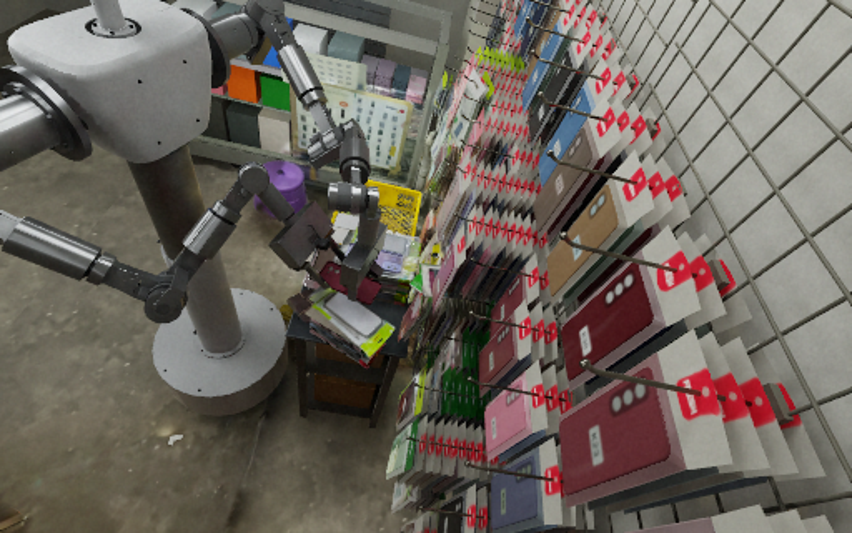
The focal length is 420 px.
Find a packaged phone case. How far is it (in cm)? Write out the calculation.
Location: (328, 308)
Endpoints: (319, 298), (382, 342)
Size in the image = √((382 - 319)² + (342 - 298)²) = 77 px
Physical size ≈ 22.0 cm
Distance = focal length · physical size / size in the image = 420 · 22.0 / 77 = 120.0 cm
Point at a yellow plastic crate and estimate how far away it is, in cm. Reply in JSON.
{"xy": [388, 190], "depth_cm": 177.8}
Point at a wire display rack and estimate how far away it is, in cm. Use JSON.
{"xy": [832, 273], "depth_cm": 29.7}
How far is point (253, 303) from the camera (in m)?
1.89
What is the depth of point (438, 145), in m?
1.70
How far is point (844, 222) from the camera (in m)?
0.34
